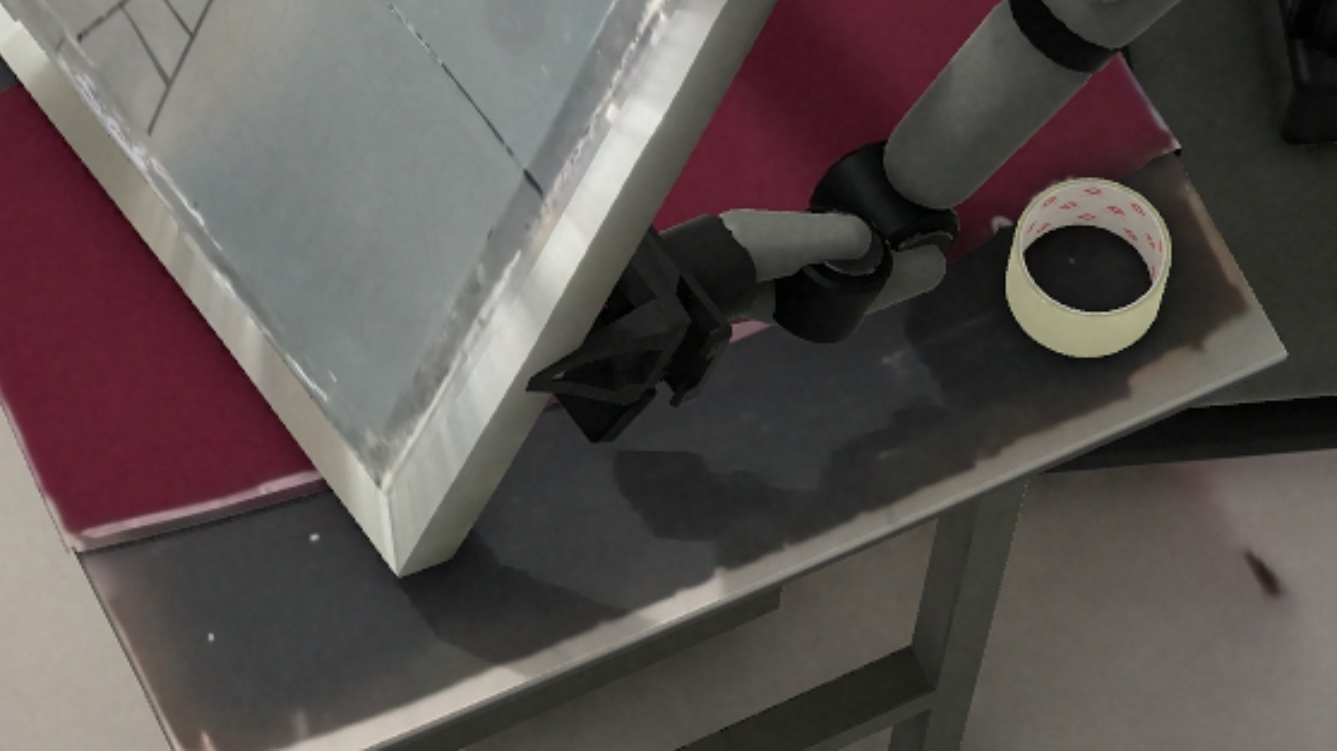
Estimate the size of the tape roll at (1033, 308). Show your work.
True span ≈ 9.7 cm
Edge pixels: (1066, 354), (1110, 180)
Span in pixels = √((1110 - 1066)² + (354 - 180)²) = 179 px
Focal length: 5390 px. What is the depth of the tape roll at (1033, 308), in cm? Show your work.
Depth = focal length · true span / span in pixels = 5390 · 9.7 / 179 = 292.1 cm
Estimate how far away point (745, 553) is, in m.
2.87
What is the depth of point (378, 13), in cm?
271.0
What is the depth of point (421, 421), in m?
2.77
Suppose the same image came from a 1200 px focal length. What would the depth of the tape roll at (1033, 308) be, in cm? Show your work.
Depth = focal length · true span / span in pixels = 1200 · 9.7 / 179 = 65.0 cm
